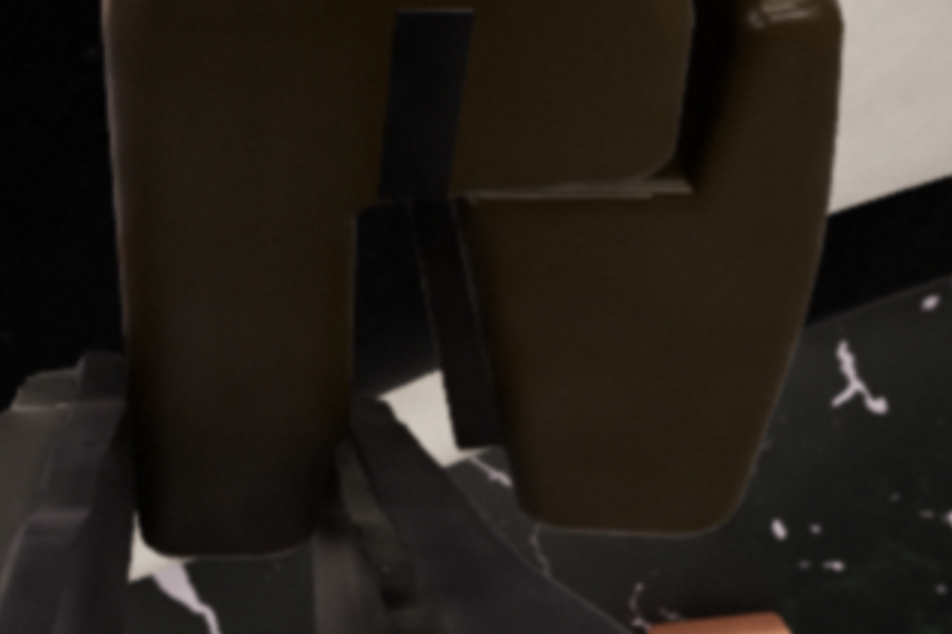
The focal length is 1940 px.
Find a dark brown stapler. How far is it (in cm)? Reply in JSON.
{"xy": [651, 151], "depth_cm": 10.7}
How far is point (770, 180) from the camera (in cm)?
11.0
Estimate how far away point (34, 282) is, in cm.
23.4
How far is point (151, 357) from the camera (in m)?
0.12
